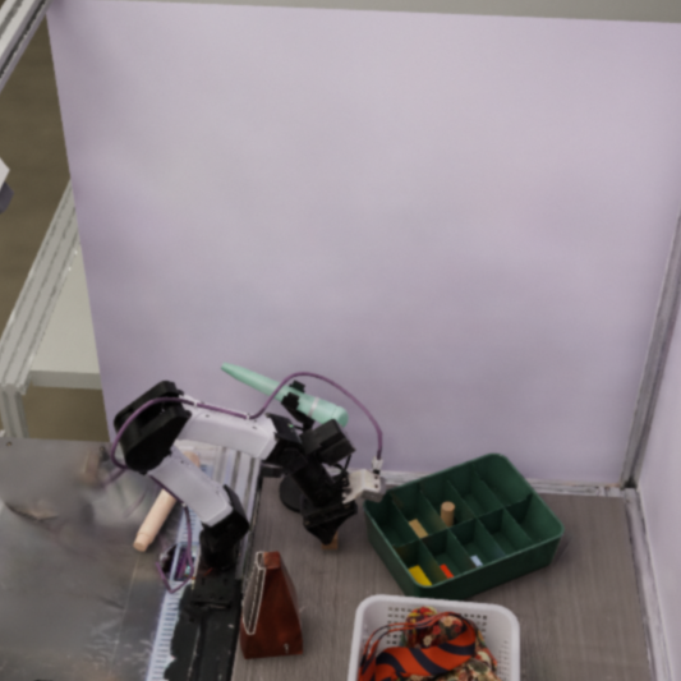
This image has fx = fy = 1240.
the point at column 483, row 464 farther than the point at column 610, row 136 by (meters) = 0.36
the brown metronome @ column 271, row 635 camera distance (meters) = 2.05
the point at column 336, row 330 depth from viewpoint (meters) = 2.29
distance from camera to the point at column 113, row 397 (meters) = 2.43
